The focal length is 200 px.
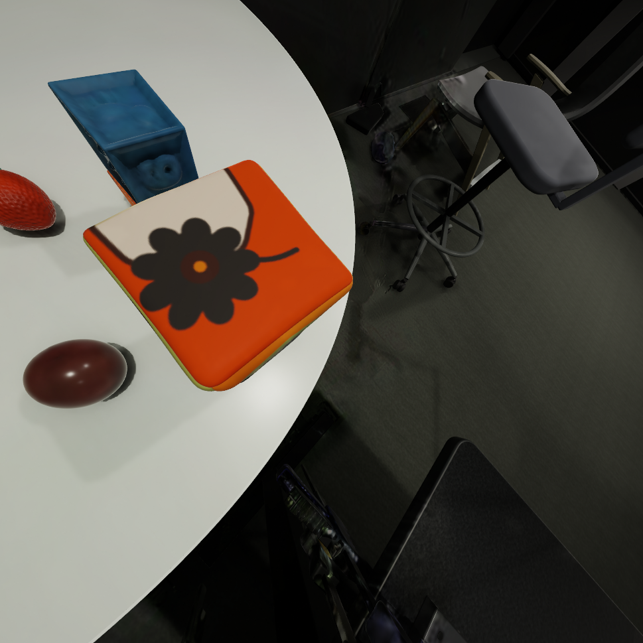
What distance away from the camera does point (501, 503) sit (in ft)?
0.774

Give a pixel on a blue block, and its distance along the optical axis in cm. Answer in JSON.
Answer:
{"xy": [106, 99], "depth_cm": 13.5}

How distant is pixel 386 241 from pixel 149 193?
1387 mm

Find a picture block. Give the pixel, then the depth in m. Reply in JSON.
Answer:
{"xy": [198, 239], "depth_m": 0.076}

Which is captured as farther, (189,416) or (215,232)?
(189,416)

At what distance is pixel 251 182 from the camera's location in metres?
0.090

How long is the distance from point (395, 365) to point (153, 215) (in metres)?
1.194

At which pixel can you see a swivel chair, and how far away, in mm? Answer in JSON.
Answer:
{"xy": [531, 138], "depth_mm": 729}

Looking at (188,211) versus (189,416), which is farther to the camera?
(189,416)

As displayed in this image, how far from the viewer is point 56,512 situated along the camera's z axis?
0.145m

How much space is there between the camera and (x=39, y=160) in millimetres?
205

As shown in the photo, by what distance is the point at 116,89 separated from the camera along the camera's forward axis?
140 millimetres

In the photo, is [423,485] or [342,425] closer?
[423,485]

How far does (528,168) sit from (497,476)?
36.30 inches

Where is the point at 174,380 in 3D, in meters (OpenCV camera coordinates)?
(-0.145, 0.059, 0.192)

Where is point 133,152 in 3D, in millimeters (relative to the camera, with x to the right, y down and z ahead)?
(-129, -114, 138)

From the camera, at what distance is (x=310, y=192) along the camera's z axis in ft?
1.007

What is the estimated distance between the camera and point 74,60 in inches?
9.67

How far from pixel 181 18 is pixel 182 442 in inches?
23.23

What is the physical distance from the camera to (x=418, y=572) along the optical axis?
0.189 metres

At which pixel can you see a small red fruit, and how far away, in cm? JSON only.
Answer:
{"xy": [0, 202], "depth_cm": 15.6}

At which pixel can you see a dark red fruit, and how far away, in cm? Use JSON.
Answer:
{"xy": [76, 385], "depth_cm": 13.3}
